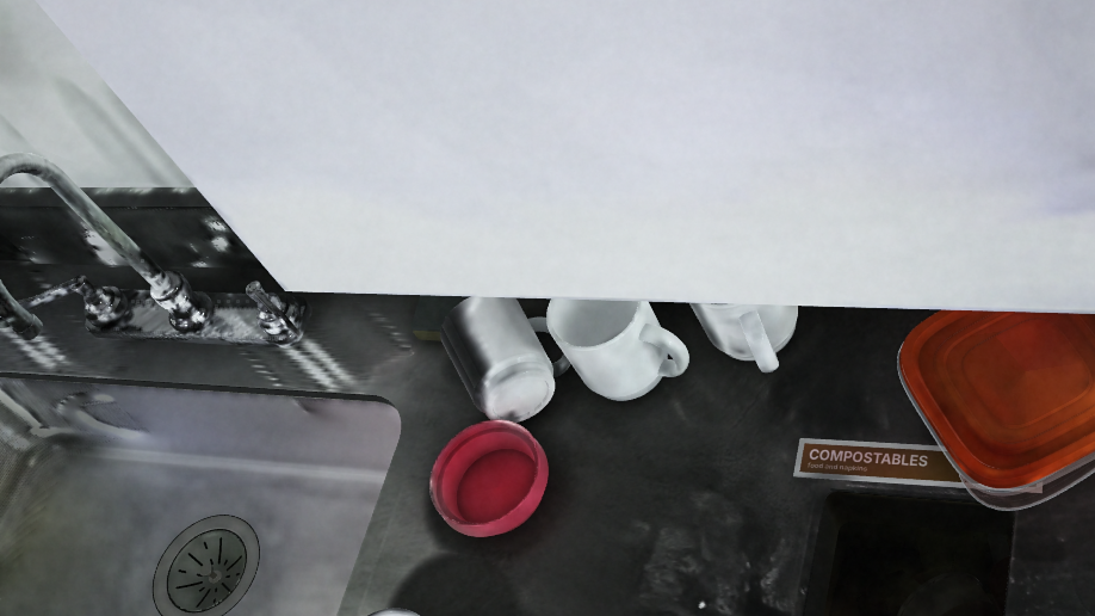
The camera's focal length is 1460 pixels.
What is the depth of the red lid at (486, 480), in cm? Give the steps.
Actual size ≈ 9.4 cm
Edge pixels: (442, 516), (536, 441)
Apparent size = √((536 − 442)² + (516 − 441)²) = 120 px
Depth = focal length × actual size ÷ apparent size = 1460 × 9.4 ÷ 120 = 114.4 cm
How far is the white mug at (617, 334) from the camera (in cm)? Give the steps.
Actual size ≈ 7.6 cm
Edge pixels: (573, 366), (652, 311)
Apparent size = √((652 − 573)² + (366 − 311)²) = 96 px
Depth = focal length × actual size ÷ apparent size = 1460 × 7.6 ÷ 96 = 115.6 cm
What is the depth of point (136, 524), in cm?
146.5
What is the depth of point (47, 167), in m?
1.201
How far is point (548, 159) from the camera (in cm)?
58.0
